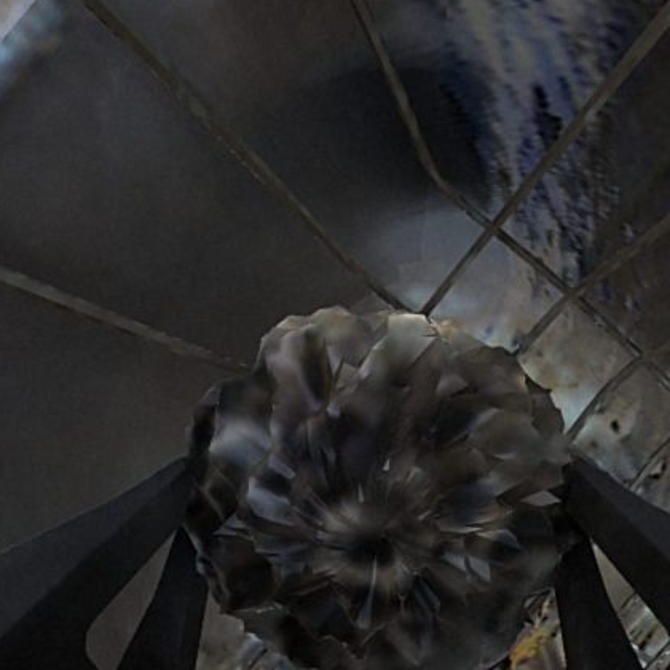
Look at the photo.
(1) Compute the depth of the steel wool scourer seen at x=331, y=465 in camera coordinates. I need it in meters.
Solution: 0.083
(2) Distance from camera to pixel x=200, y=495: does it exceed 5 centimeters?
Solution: Yes
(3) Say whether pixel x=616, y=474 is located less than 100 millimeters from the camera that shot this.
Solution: No
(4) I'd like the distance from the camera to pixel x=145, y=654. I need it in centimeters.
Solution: 8.7
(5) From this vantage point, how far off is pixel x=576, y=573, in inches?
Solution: 3.6
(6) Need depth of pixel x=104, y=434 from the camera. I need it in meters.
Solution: 0.126
